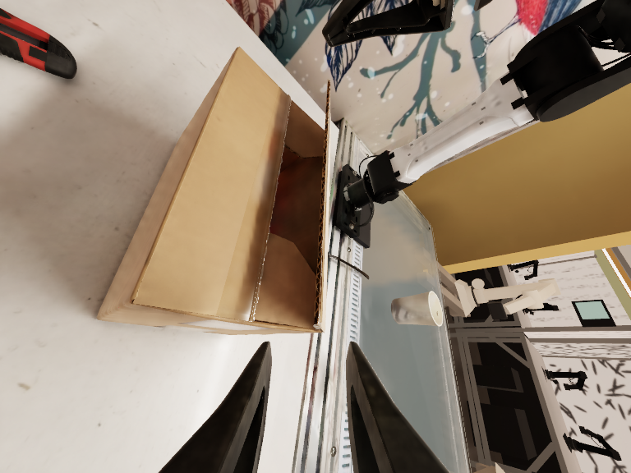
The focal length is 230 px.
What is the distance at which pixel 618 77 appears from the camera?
0.24 m

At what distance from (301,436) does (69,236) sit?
362 mm

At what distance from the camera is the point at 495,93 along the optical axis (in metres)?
0.31

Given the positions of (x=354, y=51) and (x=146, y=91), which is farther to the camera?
(x=354, y=51)

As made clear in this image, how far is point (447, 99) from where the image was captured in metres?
0.64

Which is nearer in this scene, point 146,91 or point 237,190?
point 237,190

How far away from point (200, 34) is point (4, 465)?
56.5 centimetres

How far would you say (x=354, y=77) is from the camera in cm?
62.1

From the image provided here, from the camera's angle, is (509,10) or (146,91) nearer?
(146,91)

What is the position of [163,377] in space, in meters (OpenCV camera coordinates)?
(-0.153, 0.142, 0.229)

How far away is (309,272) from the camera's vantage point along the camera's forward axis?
19.3 centimetres

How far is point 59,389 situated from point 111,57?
36.0cm

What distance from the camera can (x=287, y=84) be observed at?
55.0 centimetres

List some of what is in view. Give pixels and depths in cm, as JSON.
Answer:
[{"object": "brown cardboard box", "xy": [223, 259], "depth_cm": 14.0}, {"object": "white mug", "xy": [413, 309], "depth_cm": 54.3}]

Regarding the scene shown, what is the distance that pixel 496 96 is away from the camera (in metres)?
0.31

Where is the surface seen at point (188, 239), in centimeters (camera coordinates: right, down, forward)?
(-7.2, 0.2, 12.8)

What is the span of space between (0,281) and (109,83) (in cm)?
23.7

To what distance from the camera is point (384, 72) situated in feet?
1.97
